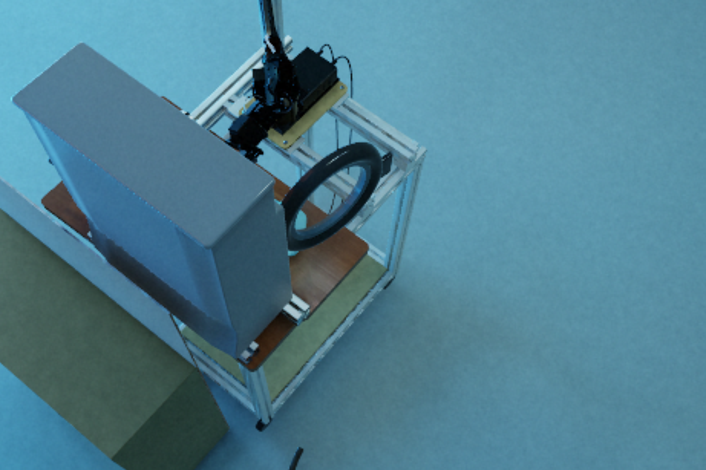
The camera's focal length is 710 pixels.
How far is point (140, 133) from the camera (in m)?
1.010
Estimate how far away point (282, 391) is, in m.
2.029
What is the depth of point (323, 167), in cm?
117.4
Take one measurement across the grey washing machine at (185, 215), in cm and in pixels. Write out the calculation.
Actual size ≈ 56.2 cm
Edges: (25, 85), (290, 301)
Size in the image = √((290 - 25)² + (301 - 85)²) = 342 px
